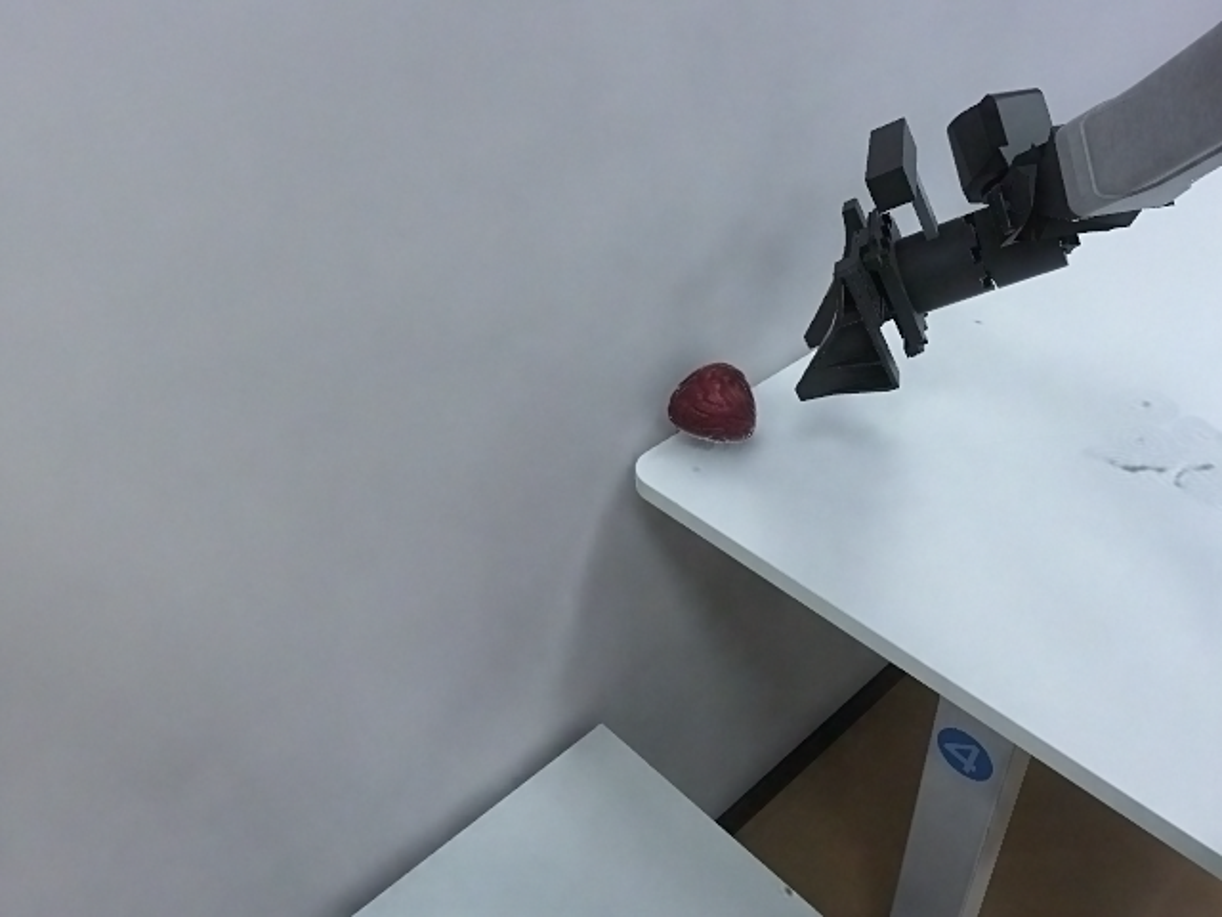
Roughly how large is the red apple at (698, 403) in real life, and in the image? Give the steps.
Real size ≈ 7.0 cm
Edge pixels: (668, 403), (755, 403)
Size in pixels = 755 − 668 = 87 px
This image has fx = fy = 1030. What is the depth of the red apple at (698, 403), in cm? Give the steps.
Depth = focal length × real size ÷ size in pixels = 1030 × 7.0 ÷ 87 = 82.9 cm
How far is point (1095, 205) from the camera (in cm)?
58.2
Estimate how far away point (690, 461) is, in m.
0.84
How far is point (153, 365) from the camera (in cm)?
54.7
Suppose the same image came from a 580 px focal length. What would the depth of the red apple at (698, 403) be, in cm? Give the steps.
Depth = focal length × real size ÷ size in pixels = 580 × 7.0 ÷ 87 = 46.7 cm
